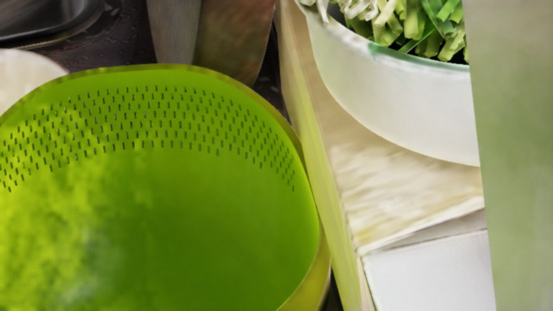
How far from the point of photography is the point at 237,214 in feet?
3.60

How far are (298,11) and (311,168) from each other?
7.3cm

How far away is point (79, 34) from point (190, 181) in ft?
0.80

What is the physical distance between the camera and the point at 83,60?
1297 mm

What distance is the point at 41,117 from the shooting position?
1.08 meters

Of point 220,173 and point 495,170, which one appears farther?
point 220,173

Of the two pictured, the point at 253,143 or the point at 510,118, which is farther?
the point at 253,143

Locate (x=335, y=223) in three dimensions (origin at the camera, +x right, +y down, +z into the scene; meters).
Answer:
(0.025, 0.029, 0.943)

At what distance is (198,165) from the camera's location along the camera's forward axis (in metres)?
1.10

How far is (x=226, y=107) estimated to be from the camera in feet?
3.55

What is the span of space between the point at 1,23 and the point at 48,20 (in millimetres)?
29

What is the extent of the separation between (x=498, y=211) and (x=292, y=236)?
63.7cm

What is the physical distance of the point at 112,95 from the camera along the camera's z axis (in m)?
1.08

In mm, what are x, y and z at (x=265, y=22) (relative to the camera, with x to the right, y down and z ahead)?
(-5, -63, 1064)

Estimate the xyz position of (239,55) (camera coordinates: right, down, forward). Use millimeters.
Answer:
(-18, -49, 1088)

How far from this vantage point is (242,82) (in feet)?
3.68

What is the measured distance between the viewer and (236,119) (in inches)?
42.62

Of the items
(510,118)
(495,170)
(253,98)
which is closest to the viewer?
(510,118)

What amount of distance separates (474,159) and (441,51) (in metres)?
0.05

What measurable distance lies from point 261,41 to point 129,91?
0.07m

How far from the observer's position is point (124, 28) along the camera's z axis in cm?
132.0

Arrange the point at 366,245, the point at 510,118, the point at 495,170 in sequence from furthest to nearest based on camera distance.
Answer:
1. the point at 366,245
2. the point at 495,170
3. the point at 510,118
